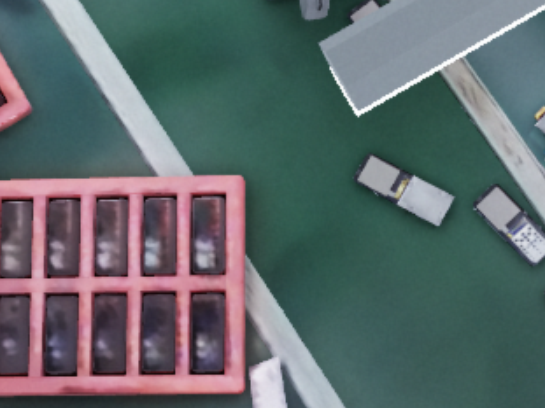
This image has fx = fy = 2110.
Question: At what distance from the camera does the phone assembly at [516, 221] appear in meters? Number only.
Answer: 3.11

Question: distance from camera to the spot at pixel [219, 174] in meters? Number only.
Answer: 3.19

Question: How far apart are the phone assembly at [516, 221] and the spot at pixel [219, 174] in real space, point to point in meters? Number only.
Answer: 0.45

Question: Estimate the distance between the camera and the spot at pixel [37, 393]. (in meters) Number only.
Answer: 3.13

